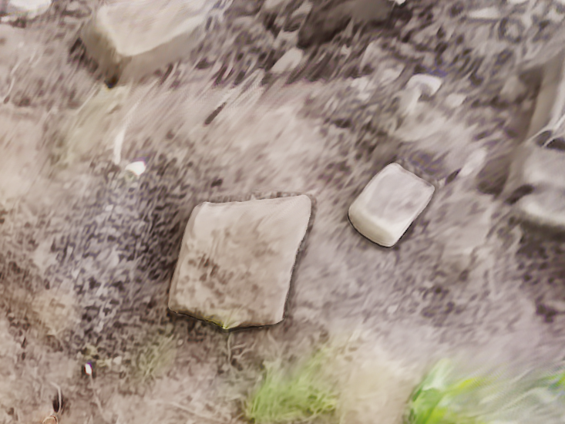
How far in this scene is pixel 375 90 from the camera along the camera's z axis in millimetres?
1647

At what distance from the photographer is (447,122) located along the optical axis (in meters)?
1.584

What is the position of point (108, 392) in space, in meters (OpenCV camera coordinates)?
(-0.296, 0.305, 1.332)

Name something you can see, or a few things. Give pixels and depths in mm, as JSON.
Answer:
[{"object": "flat brownish-grey slab", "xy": [249, 237], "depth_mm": 1387}, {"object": "small pale block", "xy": [368, 213], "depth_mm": 1435}]

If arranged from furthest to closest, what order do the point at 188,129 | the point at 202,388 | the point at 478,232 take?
the point at 188,129 > the point at 478,232 > the point at 202,388

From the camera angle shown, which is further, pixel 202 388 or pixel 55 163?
pixel 55 163

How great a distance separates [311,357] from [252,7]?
3.243 ft

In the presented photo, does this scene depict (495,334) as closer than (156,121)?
Yes

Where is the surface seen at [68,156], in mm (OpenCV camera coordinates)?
(-420, -110, 1533)

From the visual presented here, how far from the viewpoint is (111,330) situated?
4.486ft

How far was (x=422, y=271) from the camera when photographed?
141.3 cm

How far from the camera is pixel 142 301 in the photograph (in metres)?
1.380

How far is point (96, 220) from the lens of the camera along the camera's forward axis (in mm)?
1471

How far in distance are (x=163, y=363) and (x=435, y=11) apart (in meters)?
0.948

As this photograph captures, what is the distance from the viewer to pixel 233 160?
152.7 centimetres

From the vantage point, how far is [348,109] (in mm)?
1624

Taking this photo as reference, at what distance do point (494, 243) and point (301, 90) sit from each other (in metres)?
0.533

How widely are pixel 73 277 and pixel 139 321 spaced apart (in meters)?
0.152
